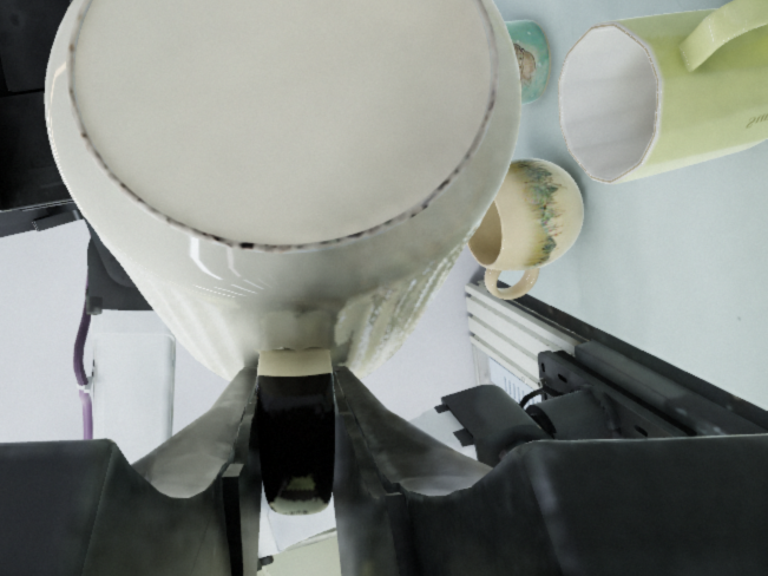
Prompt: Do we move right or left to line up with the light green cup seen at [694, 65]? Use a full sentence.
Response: The light green cup seen at [694, 65] is positioned to the gripper's right.

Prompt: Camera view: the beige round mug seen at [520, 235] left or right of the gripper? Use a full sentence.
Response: To grasp the beige round mug seen at [520, 235], the jaws have to slide right.

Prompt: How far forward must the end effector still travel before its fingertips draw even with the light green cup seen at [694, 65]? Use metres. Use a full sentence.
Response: The forward offset of the light green cup seen at [694, 65] from the gripper's fingertips along the approach axis is 0.174m.

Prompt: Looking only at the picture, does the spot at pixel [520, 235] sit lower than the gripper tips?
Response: No.

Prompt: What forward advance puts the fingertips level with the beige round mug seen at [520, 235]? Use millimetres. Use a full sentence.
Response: The approach depth from the fingertips to the beige round mug seen at [520, 235] is about 291mm.

